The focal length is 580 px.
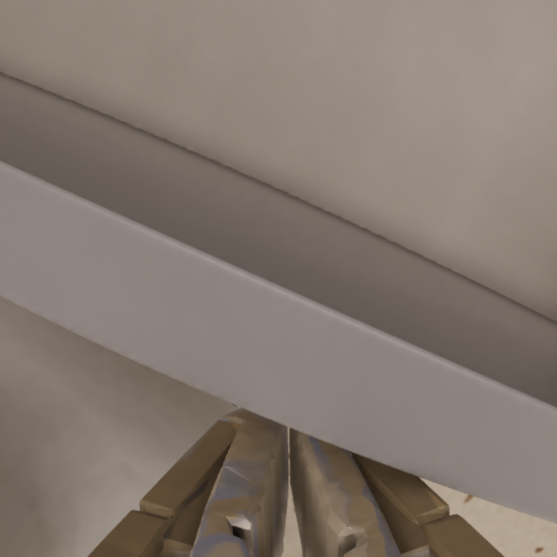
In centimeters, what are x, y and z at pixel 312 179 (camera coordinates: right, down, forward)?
(1.1, -3.3, 19.0)

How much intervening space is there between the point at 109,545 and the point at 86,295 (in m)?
0.034

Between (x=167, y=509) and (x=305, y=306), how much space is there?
0.115 feet

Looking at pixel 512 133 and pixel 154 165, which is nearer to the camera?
pixel 154 165

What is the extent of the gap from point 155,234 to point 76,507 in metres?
0.328

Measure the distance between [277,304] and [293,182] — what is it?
0.395 ft

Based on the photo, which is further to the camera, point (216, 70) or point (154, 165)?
point (216, 70)

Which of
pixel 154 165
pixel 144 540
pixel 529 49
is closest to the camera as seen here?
pixel 144 540

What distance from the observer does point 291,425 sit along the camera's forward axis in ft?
0.262

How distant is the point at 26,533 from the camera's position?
0.287 m

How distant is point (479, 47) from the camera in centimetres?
17.7

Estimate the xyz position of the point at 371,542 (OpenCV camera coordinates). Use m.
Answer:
(0.011, 0.033, 0.067)

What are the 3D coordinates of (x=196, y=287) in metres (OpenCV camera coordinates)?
(-0.011, 0.001, 0.076)

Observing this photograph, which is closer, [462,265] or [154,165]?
[154,165]

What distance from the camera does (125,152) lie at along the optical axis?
127 millimetres

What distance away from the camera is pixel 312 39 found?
17.9cm

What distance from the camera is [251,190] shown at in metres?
0.159

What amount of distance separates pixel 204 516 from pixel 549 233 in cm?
16.5

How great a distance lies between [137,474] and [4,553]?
120 mm

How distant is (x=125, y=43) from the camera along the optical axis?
0.182m

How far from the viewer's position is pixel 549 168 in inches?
7.26

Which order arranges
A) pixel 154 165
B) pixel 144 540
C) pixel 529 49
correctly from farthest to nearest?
pixel 529 49, pixel 154 165, pixel 144 540

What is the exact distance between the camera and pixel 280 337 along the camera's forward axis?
3.02 inches
